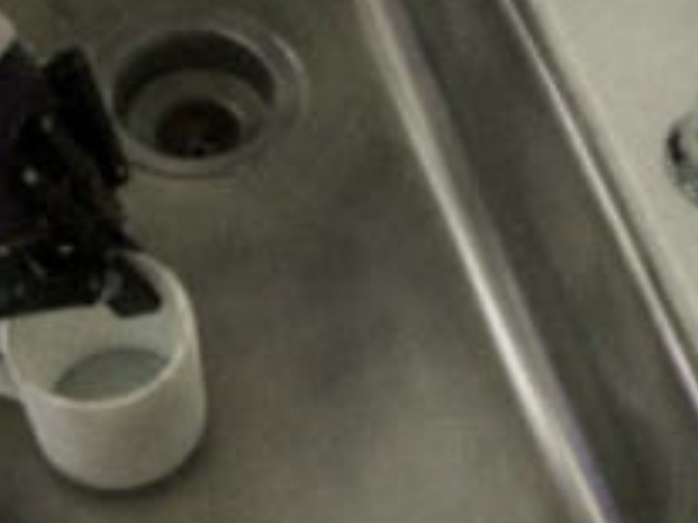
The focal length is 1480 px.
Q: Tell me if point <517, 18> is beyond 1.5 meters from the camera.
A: No.
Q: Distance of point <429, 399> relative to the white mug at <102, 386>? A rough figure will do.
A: Around 0.15 meters.
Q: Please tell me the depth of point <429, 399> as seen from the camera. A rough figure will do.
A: Around 0.71 meters.
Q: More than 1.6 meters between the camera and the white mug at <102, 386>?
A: No.
